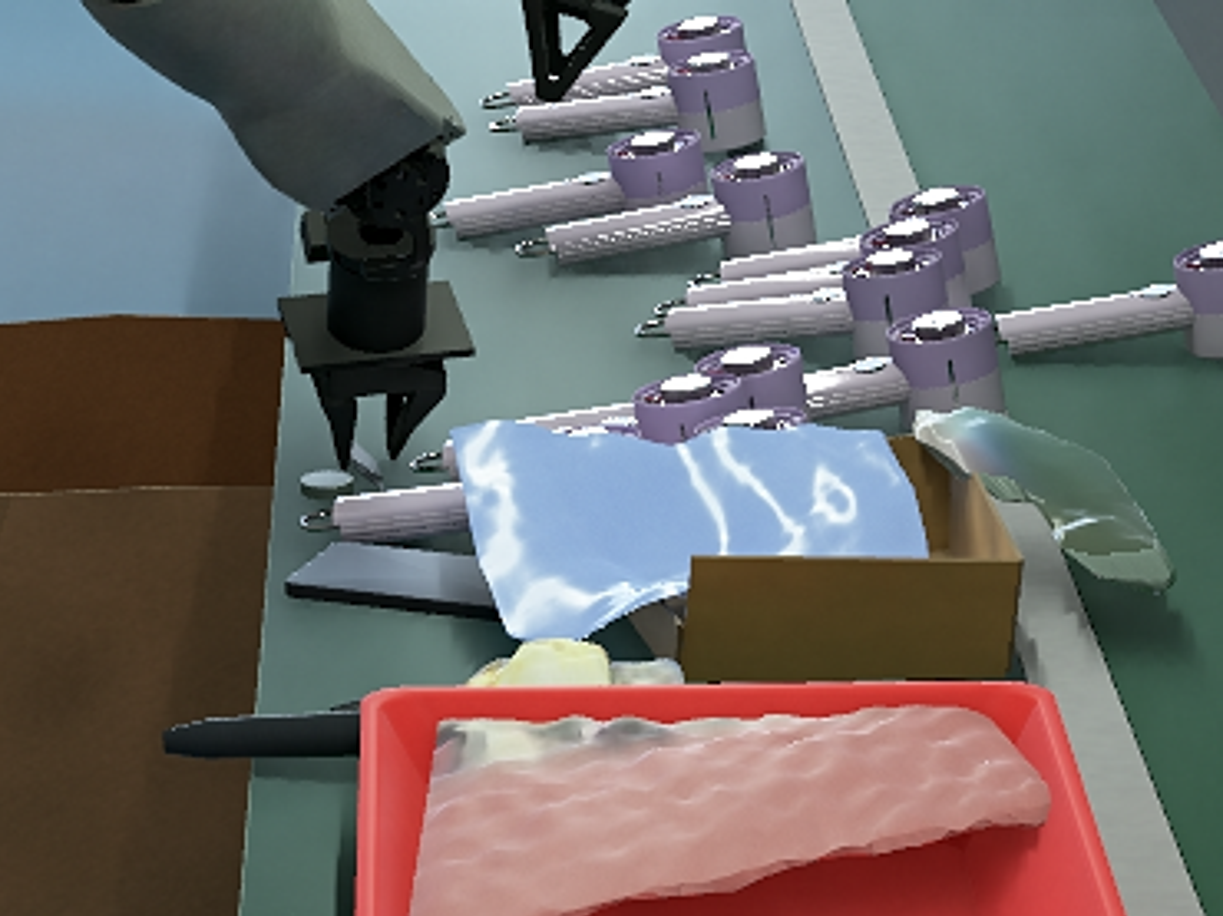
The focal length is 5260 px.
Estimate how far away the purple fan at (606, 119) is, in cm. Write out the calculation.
Physical size: about 17.5 cm
Endpoints: (522, 134), (759, 94)
Apparent size = sqrt((759 - 522)^2 + (134 - 94)^2) = 240 px
Distance from the camera = focal length * physical size / apparent size = 5260 * 17.5 / 240 = 383.5 cm
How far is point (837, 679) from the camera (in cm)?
273.7
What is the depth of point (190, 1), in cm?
265.6
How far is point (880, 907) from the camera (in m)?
2.442
